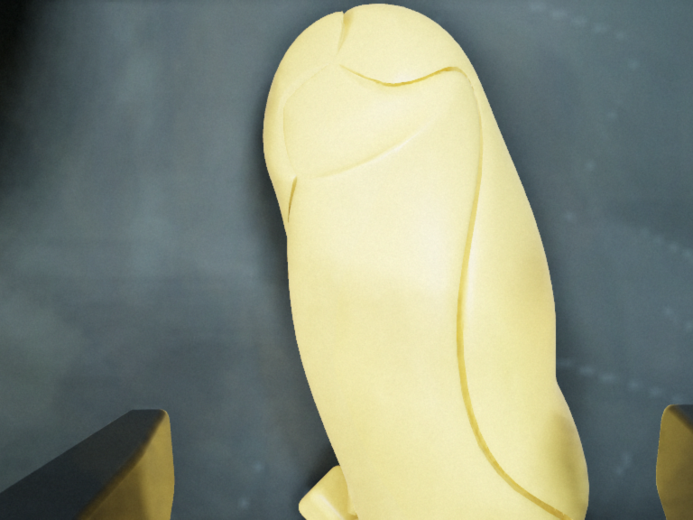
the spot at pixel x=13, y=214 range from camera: 15.2 centimetres.
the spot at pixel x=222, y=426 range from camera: 16.7 centimetres.
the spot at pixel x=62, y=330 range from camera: 16.0 centimetres.
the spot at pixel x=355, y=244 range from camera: 12.1 centimetres.
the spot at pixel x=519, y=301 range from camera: 12.5 centimetres.
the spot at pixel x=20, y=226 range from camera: 15.3 centimetres.
